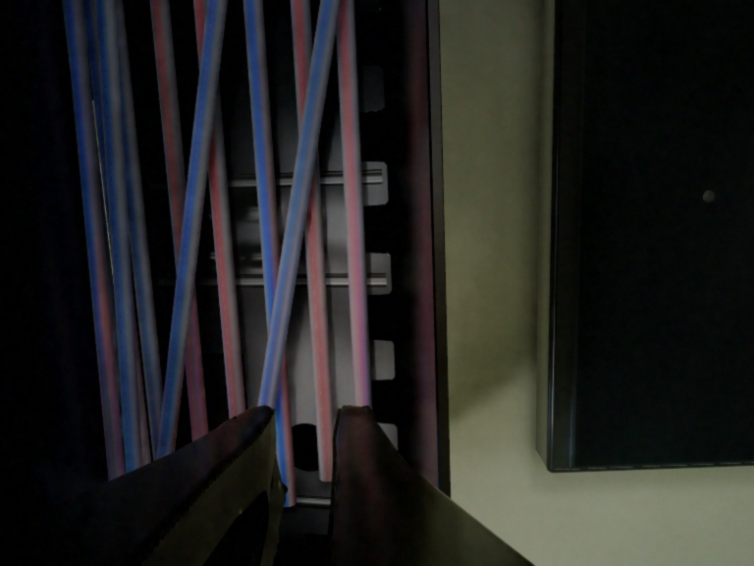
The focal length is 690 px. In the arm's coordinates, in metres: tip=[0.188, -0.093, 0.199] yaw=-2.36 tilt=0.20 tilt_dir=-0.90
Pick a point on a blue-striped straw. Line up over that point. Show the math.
Blue-striped straw: at (175, 371)
Where the gripper would land: (335, 294)
Offset right in the image ≈ -0.053 m
Offset up in the image ≈ -0.026 m
Image right, in the arm's axes = (cos(yaw), sin(yaw)) = (cos(-2.36), sin(-2.36)) = (-0.710, -0.704)
Image up, in the arm's axes = (-sin(yaw), cos(yaw)) = (0.704, -0.710)
Move = offset right · image right + offset up · image up = -0.053 · (-0.710, -0.704) + (-0.026) · (0.704, -0.710) = (0.019, 0.056) m
New position = tip + move = (0.188, -0.093) + (0.019, 0.056) = (0.207, -0.037) m
Length of the move = √(0.019² + 0.056²) = 0.059 m
Lined up before moving (within 0.02 m)? 0.059 ≥ 0.02, so no
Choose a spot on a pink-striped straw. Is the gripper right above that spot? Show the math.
Pink-striped straw: at (233, 390)
Where the gripper would land: (335, 294)
Offset right in the image ≈ -0.035 m
Offset up in the image ≈ -0.033 m
Image right, in the arm's axes = (cos(yaw), sin(yaw)) = (cos(-2.36), sin(-2.36)) = (-0.710, -0.704)
Image up, in the arm's axes = (-sin(yaw), cos(yaw)) = (0.704, -0.710)
Move = offset right · image right + offset up · image up = -0.035 · (-0.710, -0.704) + (-0.033) · (0.704, -0.710) = (0.002, 0.048) m
New position = tip + move = (0.188, -0.093) + (0.002, 0.048) = (0.190, -0.045) m
Length of the move = √(0.002² + 0.048²) = 0.048 m
Lined up (within 0.02 m)? 0.048 ≥ 0.02, so no
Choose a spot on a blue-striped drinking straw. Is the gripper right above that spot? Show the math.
Blue-striped drinking straw: at (112, 150)
Where the gripper would land: (335, 294)
Offset right in the image ≈ -0.069 m
Offset up in the image ≈ 0.045 m
Image right, in the arm's axes = (cos(yaw), sin(yaw)) = (cos(-2.36), sin(-2.36)) = (-0.710, -0.704)
Image up, in the arm's axes = (-sin(yaw), cos(yaw)) = (0.704, -0.710)
Move = offset right · image right + offset up · image up = -0.069 · (-0.710, -0.704) + 0.045 · (0.704, -0.710) = (0.081, 0.017) m
New position = tip + move = (0.188, -0.093) + (0.081, 0.017) = (0.269, -0.076) m
Length of the move = √(0.081² + 0.017²) = 0.083 m
Lined up (within 0.02 m)? 0.083 ≥ 0.02, so no
